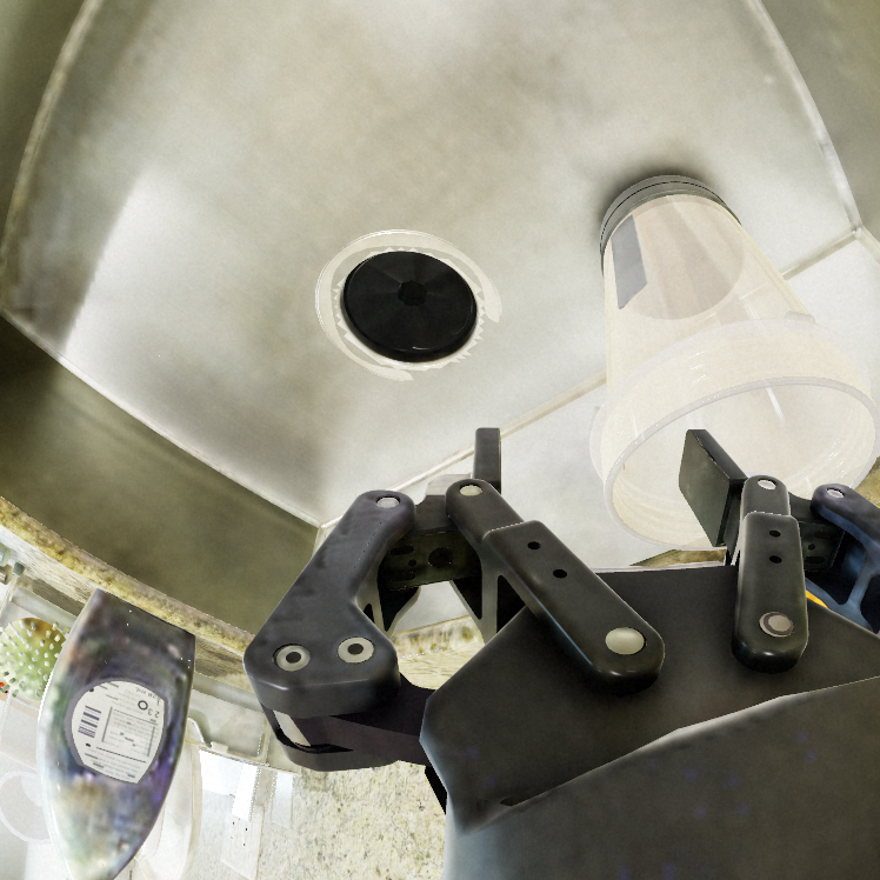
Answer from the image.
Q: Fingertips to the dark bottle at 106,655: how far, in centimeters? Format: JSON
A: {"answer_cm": 37.6}
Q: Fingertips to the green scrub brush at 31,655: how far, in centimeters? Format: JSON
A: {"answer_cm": 43.7}
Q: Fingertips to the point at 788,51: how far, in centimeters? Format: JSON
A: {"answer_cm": 20.4}
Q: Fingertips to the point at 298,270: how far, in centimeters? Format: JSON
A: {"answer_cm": 21.5}
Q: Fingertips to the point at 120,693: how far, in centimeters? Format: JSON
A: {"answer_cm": 37.7}
